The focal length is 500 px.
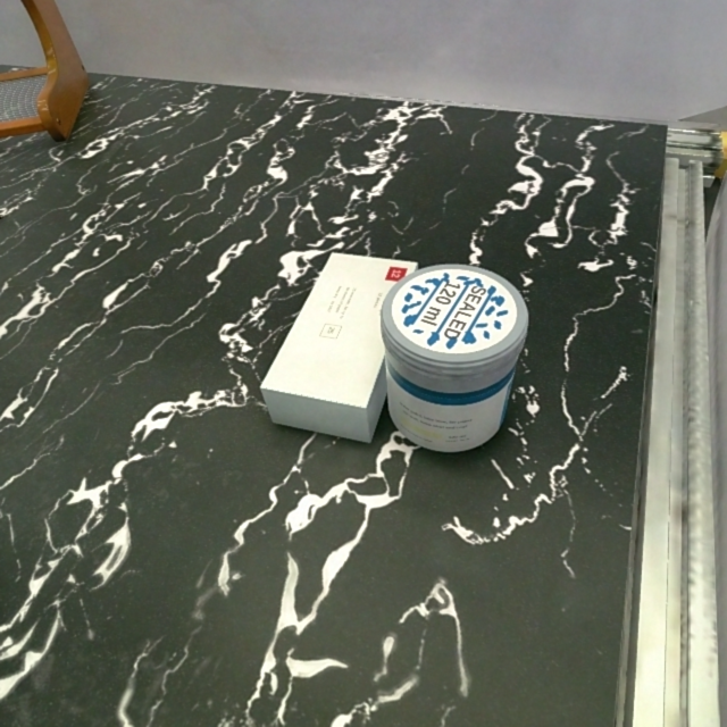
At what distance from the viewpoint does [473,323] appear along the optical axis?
215 mm

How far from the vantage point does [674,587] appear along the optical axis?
0.737ft

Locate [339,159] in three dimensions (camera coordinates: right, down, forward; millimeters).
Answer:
(-23, -190, 470)

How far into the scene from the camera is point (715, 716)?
187mm

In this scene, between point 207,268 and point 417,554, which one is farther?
point 207,268

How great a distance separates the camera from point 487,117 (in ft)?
1.66

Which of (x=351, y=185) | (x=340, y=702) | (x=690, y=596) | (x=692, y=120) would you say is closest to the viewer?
(x=340, y=702)

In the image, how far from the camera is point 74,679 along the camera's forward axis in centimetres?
20.2

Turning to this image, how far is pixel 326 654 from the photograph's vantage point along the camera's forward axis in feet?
0.66

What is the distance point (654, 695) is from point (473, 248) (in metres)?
0.28

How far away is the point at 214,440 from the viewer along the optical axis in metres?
0.27

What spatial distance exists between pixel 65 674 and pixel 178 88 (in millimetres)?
636

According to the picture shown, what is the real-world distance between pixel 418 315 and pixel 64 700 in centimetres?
20.9

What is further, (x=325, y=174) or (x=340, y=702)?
(x=325, y=174)

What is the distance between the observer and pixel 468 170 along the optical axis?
1.440ft

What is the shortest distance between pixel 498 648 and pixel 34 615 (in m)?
0.20

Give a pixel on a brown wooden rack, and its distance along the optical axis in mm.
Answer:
[68,80], 581 mm

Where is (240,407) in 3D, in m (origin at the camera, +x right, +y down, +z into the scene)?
(-0.070, 0.025, 0.286)
